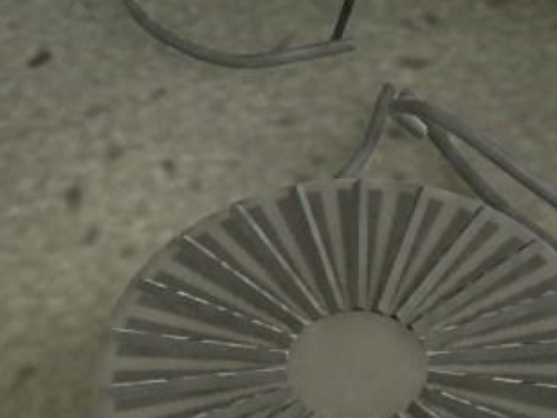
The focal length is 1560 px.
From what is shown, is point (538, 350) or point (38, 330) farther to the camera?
point (38, 330)

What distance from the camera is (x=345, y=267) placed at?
465mm

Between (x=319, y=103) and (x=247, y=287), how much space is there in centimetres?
15.6

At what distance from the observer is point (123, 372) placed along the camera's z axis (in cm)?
44.1

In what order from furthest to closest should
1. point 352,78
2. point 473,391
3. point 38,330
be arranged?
point 352,78 > point 38,330 > point 473,391

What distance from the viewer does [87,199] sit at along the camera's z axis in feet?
1.868

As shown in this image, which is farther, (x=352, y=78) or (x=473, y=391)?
(x=352, y=78)

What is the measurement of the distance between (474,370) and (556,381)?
0.023 meters

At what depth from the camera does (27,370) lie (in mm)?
518

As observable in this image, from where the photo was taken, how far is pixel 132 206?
1.857ft

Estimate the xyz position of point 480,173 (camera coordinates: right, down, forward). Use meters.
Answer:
(0.074, -0.013, 0.571)

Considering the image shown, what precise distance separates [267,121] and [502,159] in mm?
126

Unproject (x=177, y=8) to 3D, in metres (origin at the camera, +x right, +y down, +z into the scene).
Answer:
(-0.041, -0.082, 0.640)

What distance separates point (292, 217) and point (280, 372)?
60mm

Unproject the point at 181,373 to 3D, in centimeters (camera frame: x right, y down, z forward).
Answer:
(-2.7, 4.6, 44.0)

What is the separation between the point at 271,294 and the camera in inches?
18.05

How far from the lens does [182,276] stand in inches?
18.28

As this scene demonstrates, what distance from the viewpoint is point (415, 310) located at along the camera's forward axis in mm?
453

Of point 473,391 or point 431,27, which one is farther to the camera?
point 431,27

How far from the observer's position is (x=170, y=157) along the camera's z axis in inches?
22.91

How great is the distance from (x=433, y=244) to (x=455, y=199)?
0.066 ft

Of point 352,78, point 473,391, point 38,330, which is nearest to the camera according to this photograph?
point 473,391

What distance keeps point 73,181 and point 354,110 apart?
11.0 cm
